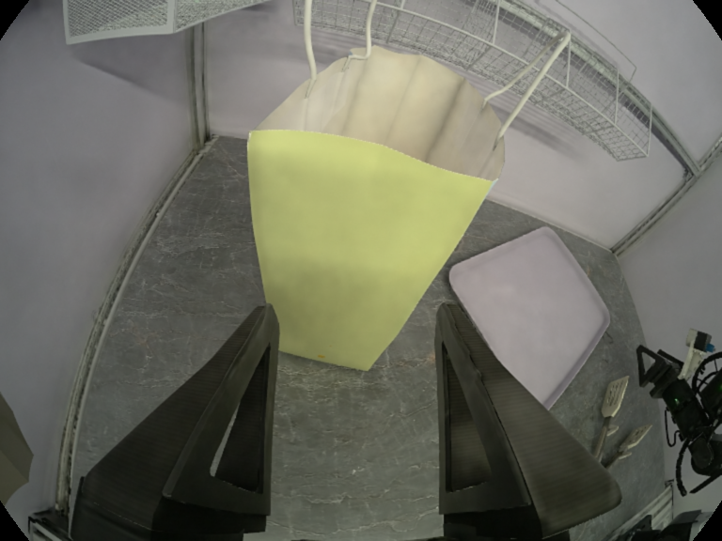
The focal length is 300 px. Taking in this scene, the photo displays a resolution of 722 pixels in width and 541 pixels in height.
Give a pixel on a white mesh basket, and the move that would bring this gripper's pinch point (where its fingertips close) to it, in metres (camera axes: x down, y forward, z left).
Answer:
[174,9], offset (-0.209, 0.024, 0.135)

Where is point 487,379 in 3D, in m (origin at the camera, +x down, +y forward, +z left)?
(0.025, 0.061, -0.029)

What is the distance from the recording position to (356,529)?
0.748 ft

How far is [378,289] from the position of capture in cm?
18.9

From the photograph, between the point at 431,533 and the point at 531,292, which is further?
the point at 531,292

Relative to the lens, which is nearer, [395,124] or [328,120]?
[328,120]

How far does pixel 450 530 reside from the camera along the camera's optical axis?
0.211 ft

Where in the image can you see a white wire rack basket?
[396, 8]

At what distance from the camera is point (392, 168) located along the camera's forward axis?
4.60 inches

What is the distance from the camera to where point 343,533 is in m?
0.22

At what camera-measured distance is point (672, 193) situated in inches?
18.79

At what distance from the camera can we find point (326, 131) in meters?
0.23

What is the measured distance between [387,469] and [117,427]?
31.0cm

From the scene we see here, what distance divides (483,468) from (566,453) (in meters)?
0.05

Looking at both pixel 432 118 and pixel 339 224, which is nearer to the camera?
pixel 339 224

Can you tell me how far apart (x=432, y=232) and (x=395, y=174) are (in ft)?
0.13

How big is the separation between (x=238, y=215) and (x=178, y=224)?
94 mm

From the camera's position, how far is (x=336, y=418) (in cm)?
29.4

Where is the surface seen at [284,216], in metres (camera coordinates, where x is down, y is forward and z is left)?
(-0.027, 0.140, 0.038)
